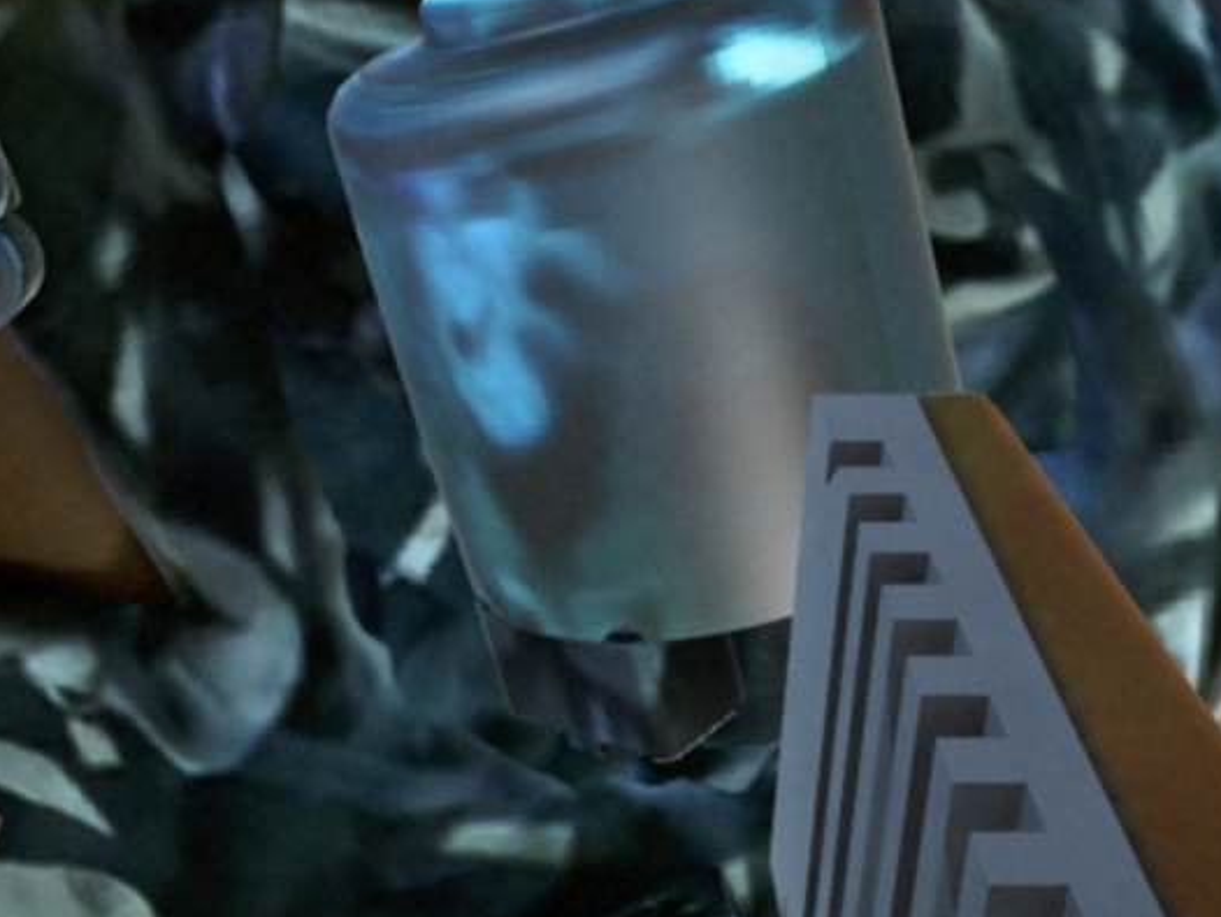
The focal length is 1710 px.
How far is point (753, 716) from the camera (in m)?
0.215
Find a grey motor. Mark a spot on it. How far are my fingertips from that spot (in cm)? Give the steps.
Where the fingertips would meet: at (394, 644), depth ~ 7.3 cm
Grey motor: at (542, 242), depth ~ 17.8 cm
Ahead = object depth - fingertip depth = 17.8 - 7.3 = 10.5 cm
Right of the fingertips ~ 0.8 cm
Down from the fingertips ~ -3.0 cm
Straight-line distance = sqrt(ahead**2 + right**2 + down**2) = sqrt(10.5**2 + 0.8**2 + (-3.0)**2) = 10.9 cm
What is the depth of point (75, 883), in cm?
28.7
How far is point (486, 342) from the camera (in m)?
0.187
